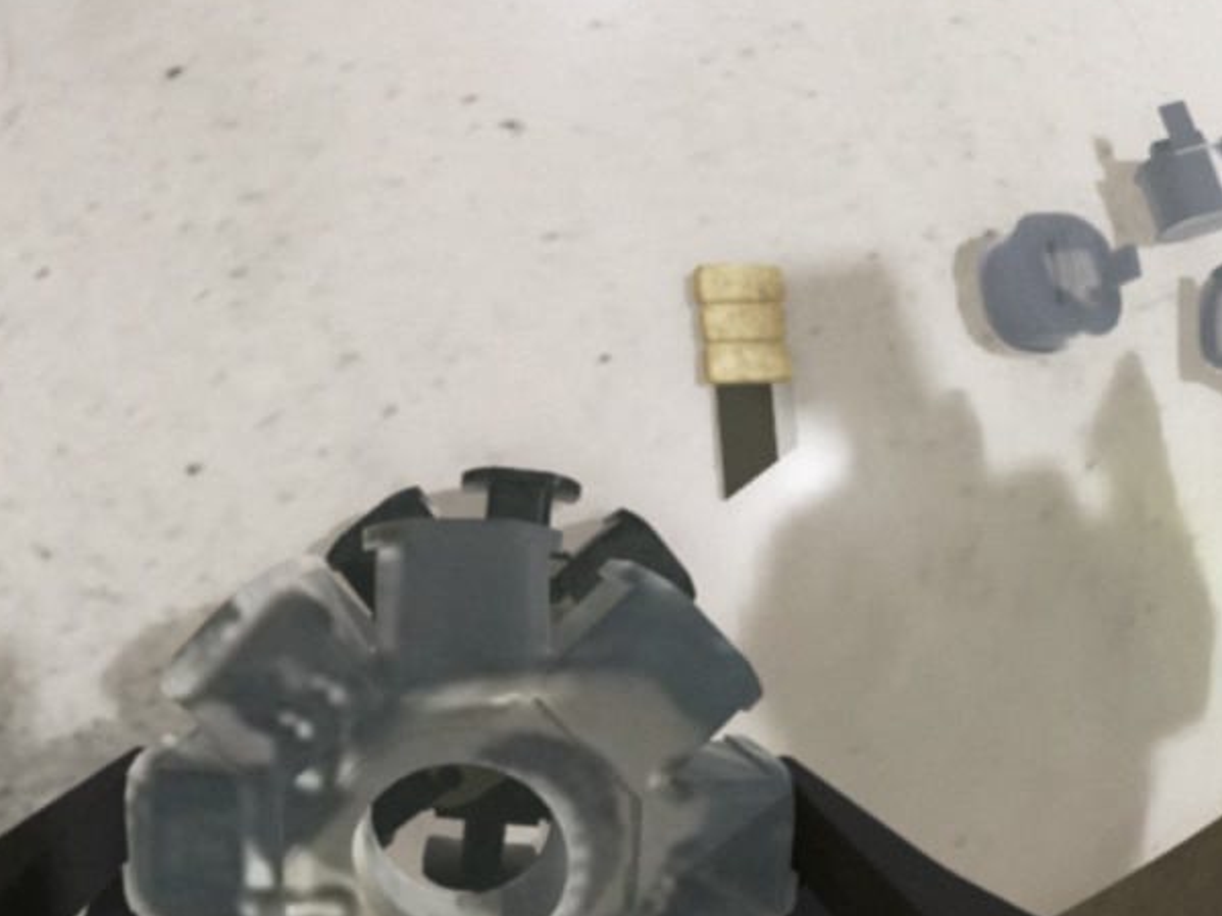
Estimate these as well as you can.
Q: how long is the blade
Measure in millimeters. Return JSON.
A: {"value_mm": 45}
